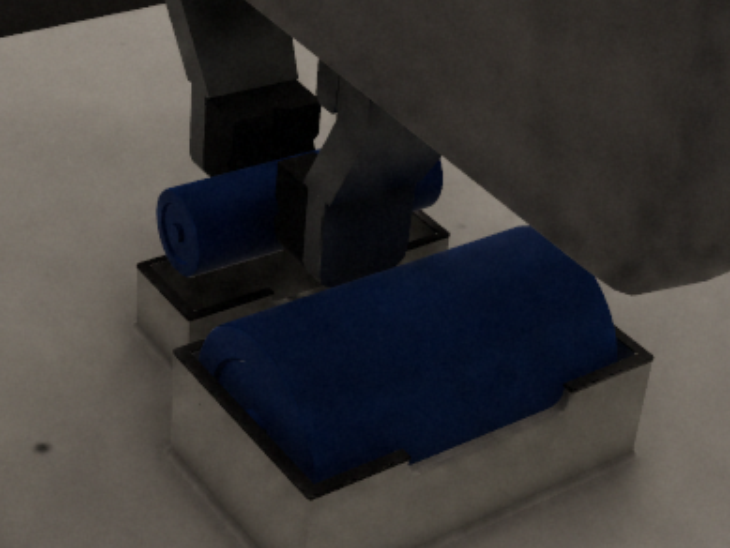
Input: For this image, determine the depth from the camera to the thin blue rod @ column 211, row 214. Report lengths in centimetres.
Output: 27.4
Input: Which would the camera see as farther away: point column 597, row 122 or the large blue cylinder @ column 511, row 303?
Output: large blue cylinder @ column 511, row 303
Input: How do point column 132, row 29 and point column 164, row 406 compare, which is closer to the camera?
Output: point column 164, row 406
